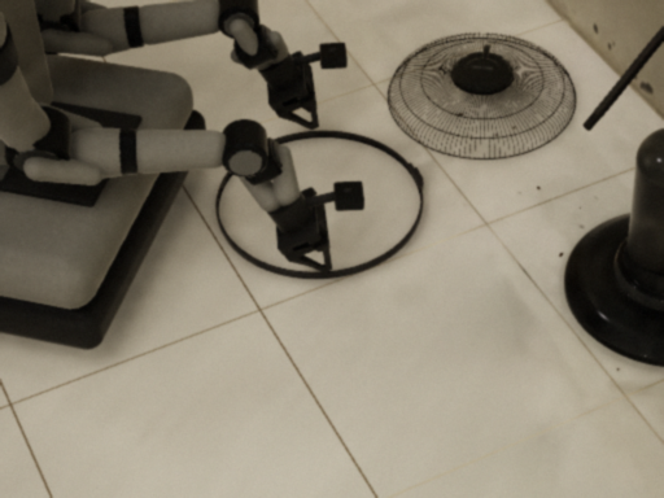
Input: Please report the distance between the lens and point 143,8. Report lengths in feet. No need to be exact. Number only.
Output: 8
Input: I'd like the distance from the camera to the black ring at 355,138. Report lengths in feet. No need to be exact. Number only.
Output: 9
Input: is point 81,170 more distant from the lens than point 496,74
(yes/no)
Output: No.
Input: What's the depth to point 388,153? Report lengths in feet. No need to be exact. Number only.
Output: 8
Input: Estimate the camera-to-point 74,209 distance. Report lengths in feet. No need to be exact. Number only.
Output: 7
